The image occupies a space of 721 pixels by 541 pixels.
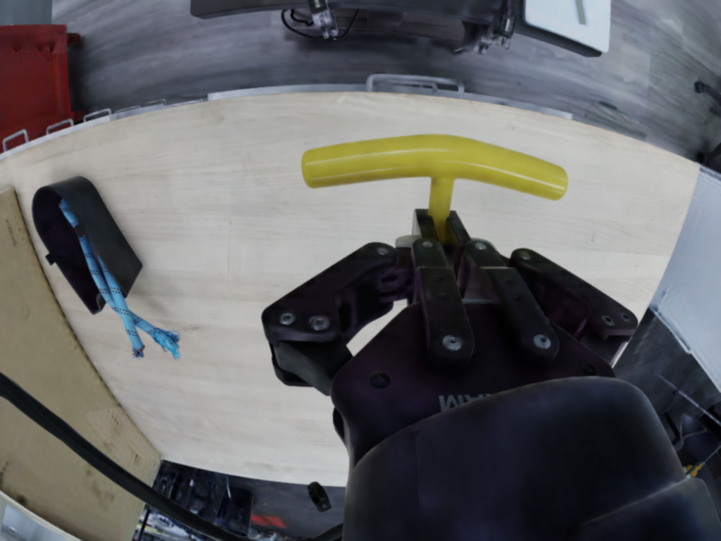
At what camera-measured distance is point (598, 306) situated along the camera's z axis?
0.093 metres

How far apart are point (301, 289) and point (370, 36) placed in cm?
111.1

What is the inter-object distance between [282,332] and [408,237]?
0.256 feet

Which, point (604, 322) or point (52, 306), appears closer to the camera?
point (604, 322)

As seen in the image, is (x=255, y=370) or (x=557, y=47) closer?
(x=255, y=370)

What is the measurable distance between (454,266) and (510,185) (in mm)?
47

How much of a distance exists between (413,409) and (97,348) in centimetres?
64.1

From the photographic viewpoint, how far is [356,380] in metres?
0.075

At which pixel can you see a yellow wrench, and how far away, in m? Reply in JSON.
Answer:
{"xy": [527, 172], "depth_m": 0.132}

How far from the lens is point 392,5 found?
1.038ft

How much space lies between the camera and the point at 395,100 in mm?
267

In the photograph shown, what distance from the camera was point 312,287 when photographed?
0.336 feet

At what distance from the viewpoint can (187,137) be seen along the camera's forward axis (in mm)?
281

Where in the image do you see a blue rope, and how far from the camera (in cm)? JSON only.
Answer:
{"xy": [161, 334], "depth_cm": 34.9}

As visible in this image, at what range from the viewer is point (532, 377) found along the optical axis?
0.242ft

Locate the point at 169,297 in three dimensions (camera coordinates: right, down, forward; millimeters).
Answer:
(-257, 36, 387)

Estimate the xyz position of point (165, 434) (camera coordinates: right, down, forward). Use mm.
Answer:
(-457, 384, 602)

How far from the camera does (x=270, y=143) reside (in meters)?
0.289

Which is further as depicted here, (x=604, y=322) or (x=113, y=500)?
(x=113, y=500)
